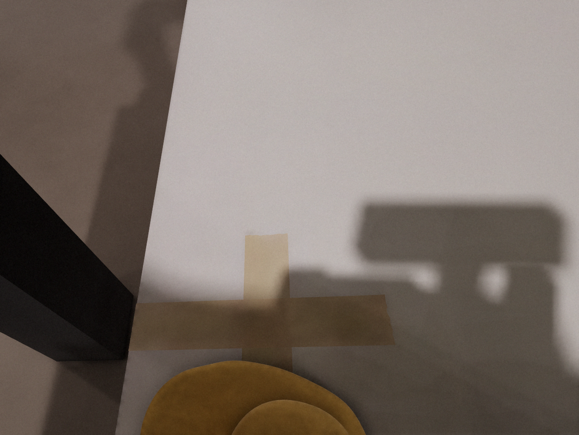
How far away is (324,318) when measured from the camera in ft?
0.78

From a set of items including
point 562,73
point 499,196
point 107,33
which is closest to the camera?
point 499,196

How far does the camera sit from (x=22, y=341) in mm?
885

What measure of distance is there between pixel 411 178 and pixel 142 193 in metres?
1.03

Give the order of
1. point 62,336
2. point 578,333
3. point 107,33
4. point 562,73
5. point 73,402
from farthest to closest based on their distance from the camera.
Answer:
point 107,33 > point 73,402 > point 62,336 > point 562,73 > point 578,333

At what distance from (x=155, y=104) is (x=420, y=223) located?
1.23m

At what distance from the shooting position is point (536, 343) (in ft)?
0.73

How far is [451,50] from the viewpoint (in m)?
0.32

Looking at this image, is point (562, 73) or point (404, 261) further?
point (562, 73)

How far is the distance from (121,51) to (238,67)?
131.5 cm

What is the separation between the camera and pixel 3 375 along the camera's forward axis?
100.6cm

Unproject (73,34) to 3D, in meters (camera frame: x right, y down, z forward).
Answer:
(-0.681, -0.578, 1.541)

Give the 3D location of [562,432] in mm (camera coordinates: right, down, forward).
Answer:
(115, 90, 204)

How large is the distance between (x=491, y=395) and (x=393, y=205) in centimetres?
10.4

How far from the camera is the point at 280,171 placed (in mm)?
282

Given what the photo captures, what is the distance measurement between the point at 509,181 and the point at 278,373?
16.5 centimetres

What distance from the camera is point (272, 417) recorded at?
0.509 ft

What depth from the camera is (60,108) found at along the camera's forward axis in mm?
1381

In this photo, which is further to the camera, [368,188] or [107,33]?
[107,33]

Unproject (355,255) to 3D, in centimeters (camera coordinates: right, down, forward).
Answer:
(3.4, 2.0, 25.2)

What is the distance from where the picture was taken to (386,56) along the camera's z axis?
1.061 ft

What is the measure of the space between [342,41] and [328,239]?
0.501 ft
